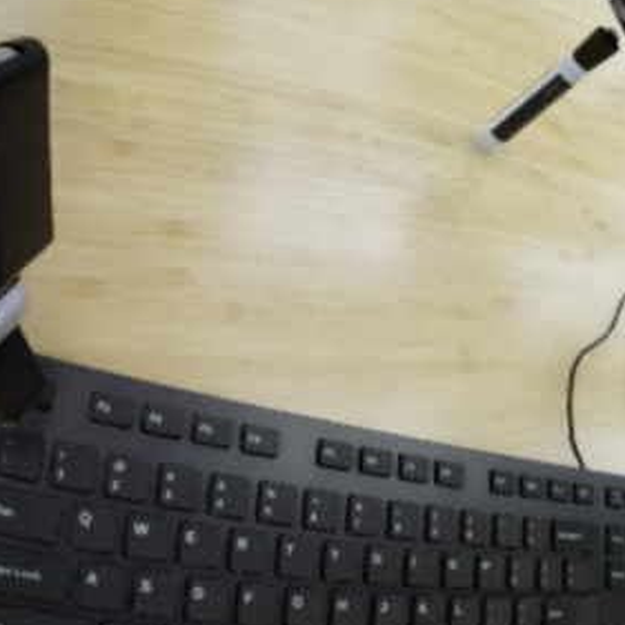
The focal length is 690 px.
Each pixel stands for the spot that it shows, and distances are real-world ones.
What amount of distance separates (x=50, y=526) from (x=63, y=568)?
14 millimetres

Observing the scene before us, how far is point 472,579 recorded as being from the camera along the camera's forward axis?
0.908 ft

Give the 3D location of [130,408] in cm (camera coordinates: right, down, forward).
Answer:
(-6.4, 3.3, 23.2)

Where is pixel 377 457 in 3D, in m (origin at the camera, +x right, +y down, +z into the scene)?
(0.026, 0.058, 0.272)

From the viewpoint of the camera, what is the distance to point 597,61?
13.62 inches

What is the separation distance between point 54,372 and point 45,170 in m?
0.086

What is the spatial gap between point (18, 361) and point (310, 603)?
0.441 ft

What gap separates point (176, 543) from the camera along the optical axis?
0.747 ft

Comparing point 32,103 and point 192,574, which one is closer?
point 32,103

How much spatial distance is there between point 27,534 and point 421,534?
0.156 metres

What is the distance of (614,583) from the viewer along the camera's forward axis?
0.311m

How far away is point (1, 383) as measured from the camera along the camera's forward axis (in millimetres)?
185

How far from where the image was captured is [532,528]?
0.297 meters

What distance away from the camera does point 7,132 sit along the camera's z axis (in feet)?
0.468

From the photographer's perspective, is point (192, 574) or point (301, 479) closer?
point (192, 574)

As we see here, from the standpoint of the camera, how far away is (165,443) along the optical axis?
0.777 ft

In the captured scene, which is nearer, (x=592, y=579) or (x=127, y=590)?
(x=127, y=590)

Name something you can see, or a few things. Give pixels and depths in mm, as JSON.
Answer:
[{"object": "black keyboard", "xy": [488, 572], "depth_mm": 278}, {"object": "marker", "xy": [530, 101], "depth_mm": 385}]
